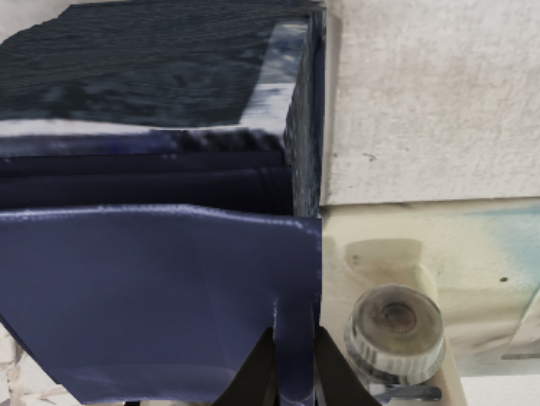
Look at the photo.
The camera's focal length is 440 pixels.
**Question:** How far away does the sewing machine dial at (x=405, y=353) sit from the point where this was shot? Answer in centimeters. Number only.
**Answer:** 17.0

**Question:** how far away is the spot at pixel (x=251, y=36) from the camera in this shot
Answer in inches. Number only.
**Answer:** 4.5

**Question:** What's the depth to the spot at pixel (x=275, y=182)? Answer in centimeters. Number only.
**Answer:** 9.3

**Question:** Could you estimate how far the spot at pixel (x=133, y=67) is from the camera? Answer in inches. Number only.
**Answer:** 4.1

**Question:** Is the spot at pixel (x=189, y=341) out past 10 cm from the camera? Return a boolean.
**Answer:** true

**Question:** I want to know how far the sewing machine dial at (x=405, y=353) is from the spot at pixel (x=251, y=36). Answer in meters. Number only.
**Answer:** 0.129

